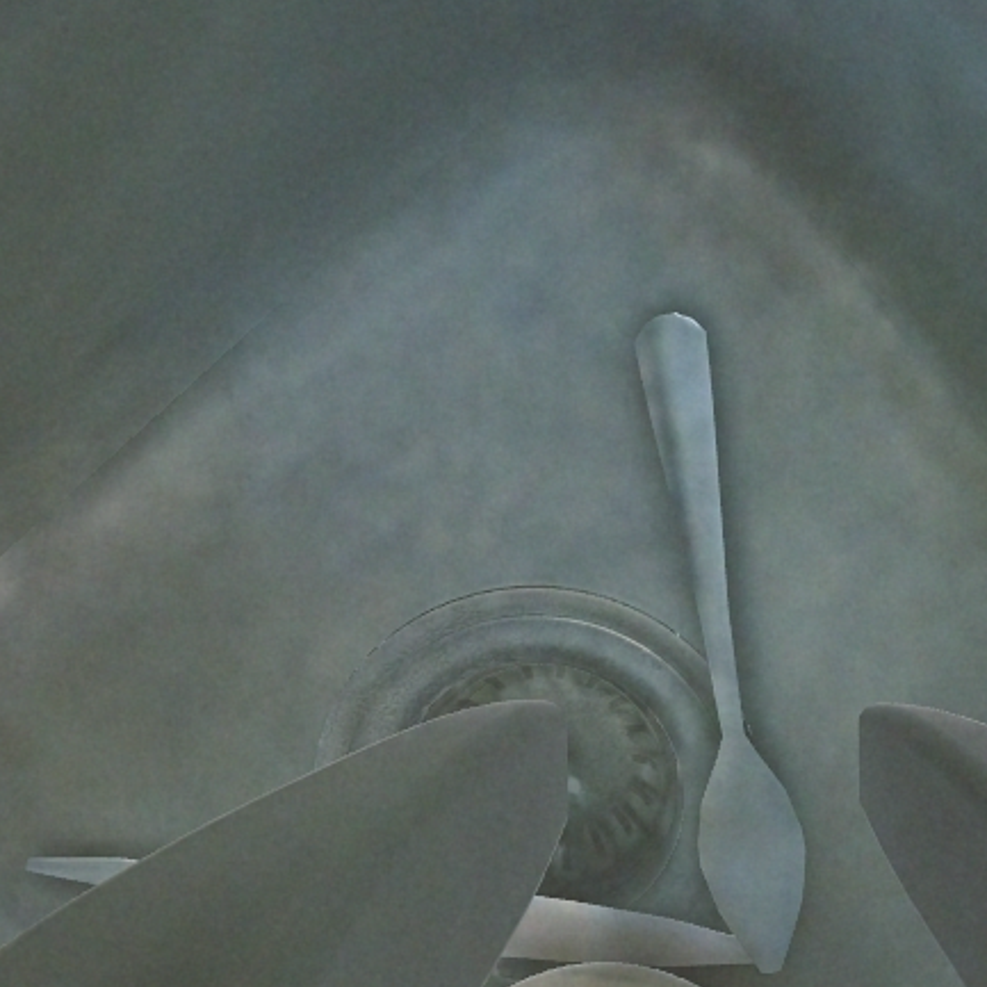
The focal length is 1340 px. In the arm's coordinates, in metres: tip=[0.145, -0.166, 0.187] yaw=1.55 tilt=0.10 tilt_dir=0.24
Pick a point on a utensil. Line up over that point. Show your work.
Utensil: at (757, 830)
Where the gripper would land: (670, 434)
Gap right in the picture ≈ 0.025 m
Gap up in the picture ≈ -0.117 m
Picture right, in the arm's axes = (cos(yaw), sin(yaw)) = (cos(1.55), sin(1.55)) = (0.021, 1.000)
Picture up, in the arm's axes = (-sin(yaw), cos(yaw)) = (-1.000, 0.021)
Move = gap right × picture right + gap up × picture up = 0.025 × (0.021, 1.000) + (-0.117) × (-1.000, 0.021) = (0.118, 0.023) m
Target = tip + move = (0.145, -0.166) + (0.118, 0.023) = (0.263, -0.143) m
Length of the move = √(0.118² + 0.023²) = 0.120 m
Lined up before the move (within 0.02 m)? 0.120 ≥ 0.02, so no
